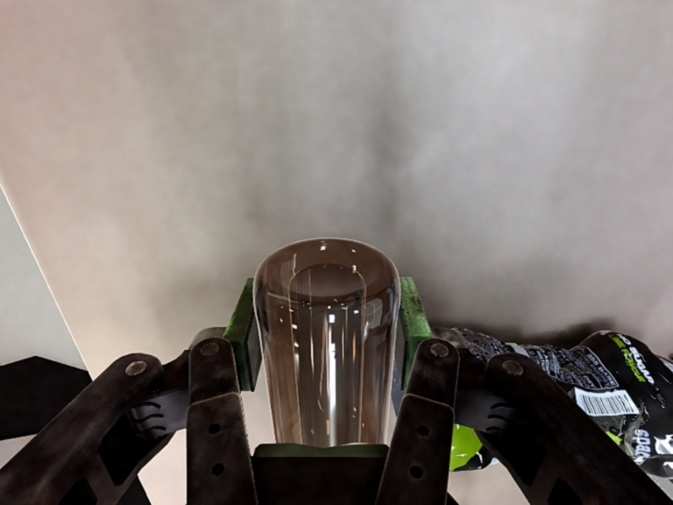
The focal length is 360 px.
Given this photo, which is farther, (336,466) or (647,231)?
(647,231)

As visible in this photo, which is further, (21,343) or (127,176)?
(21,343)

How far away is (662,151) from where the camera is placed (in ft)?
0.478

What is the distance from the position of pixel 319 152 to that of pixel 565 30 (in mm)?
98

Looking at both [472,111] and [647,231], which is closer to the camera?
[472,111]

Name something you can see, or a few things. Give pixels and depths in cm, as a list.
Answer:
- brown glass bottle (343, 323): 10.5 cm

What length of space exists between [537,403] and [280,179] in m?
0.119

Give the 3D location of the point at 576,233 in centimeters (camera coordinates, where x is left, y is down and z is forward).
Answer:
(-10.9, -0.9, 16.3)

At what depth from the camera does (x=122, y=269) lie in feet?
0.569

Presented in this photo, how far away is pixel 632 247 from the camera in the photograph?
167 mm

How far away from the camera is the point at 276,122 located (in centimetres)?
14.1

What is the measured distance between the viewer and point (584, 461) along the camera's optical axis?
73 millimetres

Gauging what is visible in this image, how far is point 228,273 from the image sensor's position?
0.174 metres

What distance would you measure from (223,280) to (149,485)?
192 millimetres

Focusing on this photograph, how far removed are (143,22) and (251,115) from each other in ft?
0.151

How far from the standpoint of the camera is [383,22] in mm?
125

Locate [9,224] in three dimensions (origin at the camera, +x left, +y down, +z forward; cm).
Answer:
(100.8, -8.8, 110.3)

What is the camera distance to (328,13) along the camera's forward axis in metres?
0.124
